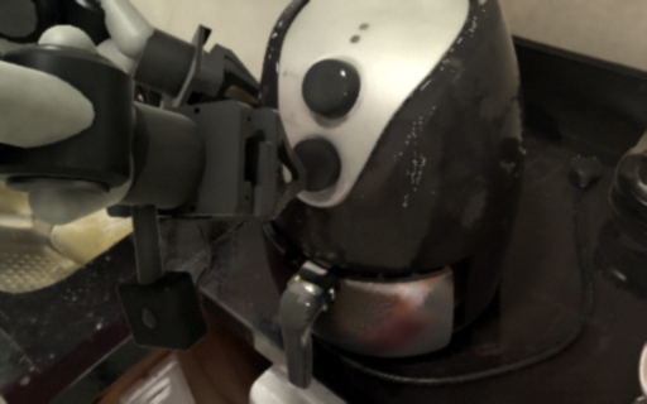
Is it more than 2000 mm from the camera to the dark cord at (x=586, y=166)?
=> Nope.
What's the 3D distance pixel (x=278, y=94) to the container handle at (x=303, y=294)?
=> 179 mm.
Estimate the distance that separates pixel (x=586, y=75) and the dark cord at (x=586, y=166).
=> 157 mm.
